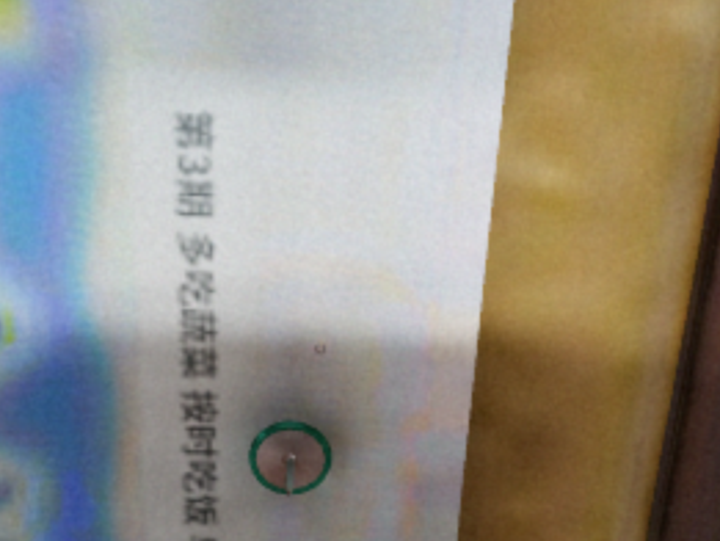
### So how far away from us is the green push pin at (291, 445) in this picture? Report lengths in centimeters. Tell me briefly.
Around 12.8 centimeters.

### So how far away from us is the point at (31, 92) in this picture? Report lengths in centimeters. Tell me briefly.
Around 11.4 centimeters.

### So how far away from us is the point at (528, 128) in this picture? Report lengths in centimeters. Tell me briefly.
Around 11.9 centimeters.

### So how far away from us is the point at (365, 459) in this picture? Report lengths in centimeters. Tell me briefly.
Around 13.3 centimeters.

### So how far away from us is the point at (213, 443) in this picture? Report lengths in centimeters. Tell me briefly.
Around 13.1 centimeters.

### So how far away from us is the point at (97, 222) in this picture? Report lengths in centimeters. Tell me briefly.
Around 12.0 centimeters.

